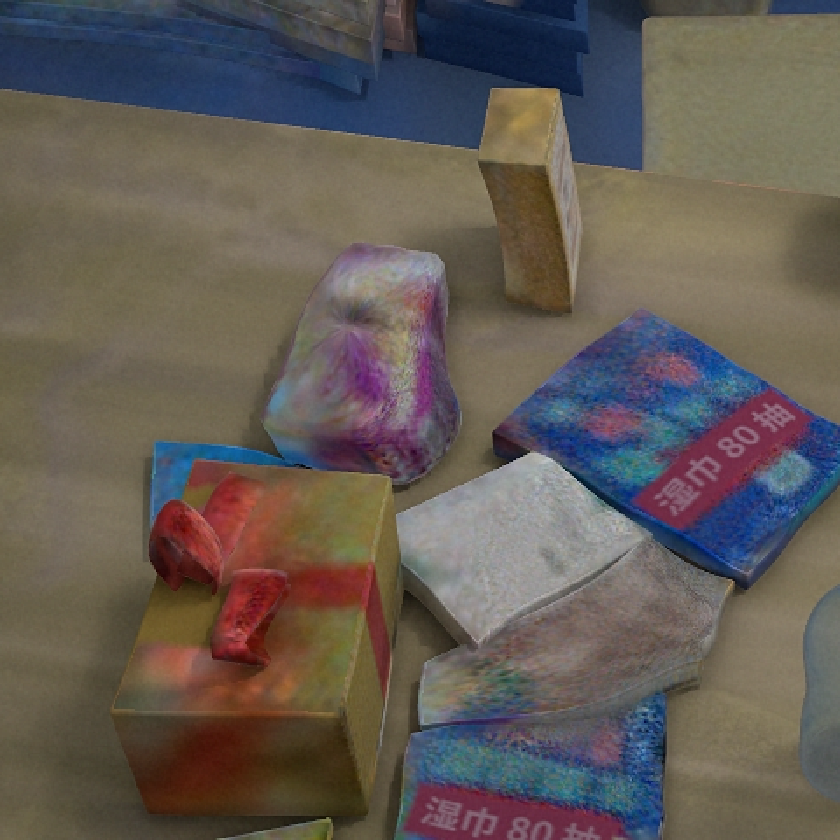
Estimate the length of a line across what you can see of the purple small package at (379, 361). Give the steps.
Physical size ≈ 12.7 cm
Endpoints: (290, 345), (449, 375)
Size in the image = √((449 − 290)² + (375 − 345)²) = 162 px
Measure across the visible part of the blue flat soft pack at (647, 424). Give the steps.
Physical size ≈ 23.2 cm
Endpoints: (555, 374), (811, 514)
Size in the image = √((811 − 555)² + (514 − 374)²) = 292 px
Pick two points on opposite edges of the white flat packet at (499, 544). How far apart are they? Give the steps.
Physical size ≈ 15.3 cm
Endpoints: (415, 596), (589, 490)
Size in the image = √((589 − 415)² + (596 − 490)²) = 204 px
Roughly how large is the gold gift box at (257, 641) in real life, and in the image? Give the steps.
Physical size ≈ 24.4 cm
Endpoints: (232, 815), (284, 467)
Size in the image = √((284 − 232)² + (815 − 467)²) = 352 px
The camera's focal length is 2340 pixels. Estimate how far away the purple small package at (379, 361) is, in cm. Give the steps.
Distance from the camera = focal length × physical size ÷ size in the image = 2340 × 12.7 ÷ 162 = 183.4 cm
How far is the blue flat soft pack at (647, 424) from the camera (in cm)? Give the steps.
Distance from the camera = focal length × physical size ÷ size in the image = 2340 × 23.2 ÷ 292 = 185.9 cm
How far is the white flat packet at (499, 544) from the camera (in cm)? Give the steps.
Distance from the camera = focal length × physical size ÷ size in the image = 2340 × 15.3 ÷ 204 = 175.5 cm
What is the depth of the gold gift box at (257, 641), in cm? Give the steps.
Distance from the camera = focal length × physical size ÷ size in the image = 2340 × 24.4 ÷ 352 = 162.2 cm
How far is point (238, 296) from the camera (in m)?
1.94
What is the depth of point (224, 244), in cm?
197.9
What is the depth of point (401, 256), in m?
1.89
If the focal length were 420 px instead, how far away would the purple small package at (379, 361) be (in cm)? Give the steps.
Distance from the camera = focal length × physical size ÷ size in the image = 420 × 12.7 ÷ 162 = 32.9 cm
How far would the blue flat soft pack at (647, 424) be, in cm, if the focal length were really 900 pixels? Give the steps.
Distance from the camera = focal length × physical size ÷ size in the image = 900 × 23.2 ÷ 292 = 71.5 cm
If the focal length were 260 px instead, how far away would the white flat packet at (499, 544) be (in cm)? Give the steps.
Distance from the camera = focal length × physical size ÷ size in the image = 260 × 15.3 ÷ 204 = 19.5 cm
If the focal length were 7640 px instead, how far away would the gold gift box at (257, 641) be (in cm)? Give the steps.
Distance from the camera = focal length × physical size ÷ size in the image = 7640 × 24.4 ÷ 352 = 529.6 cm
